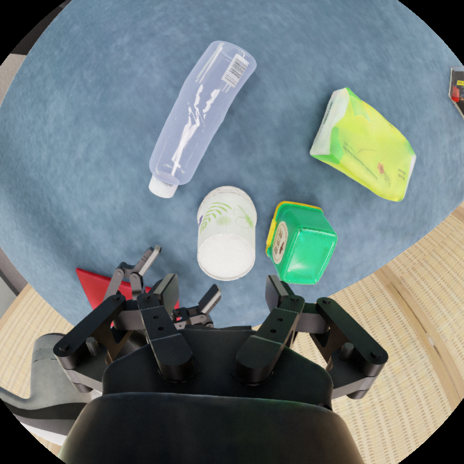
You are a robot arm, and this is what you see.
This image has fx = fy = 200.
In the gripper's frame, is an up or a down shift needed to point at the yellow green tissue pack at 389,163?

up

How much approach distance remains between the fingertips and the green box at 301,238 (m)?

about 0.058 meters

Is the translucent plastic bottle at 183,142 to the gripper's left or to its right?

left

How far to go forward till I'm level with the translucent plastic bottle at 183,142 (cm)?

about 4.1 centimeters

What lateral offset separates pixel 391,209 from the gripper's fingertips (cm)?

right: 28.8 centimeters

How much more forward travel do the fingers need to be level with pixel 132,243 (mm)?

about 142 millimeters

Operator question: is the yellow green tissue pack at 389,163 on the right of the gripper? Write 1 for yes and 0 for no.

1

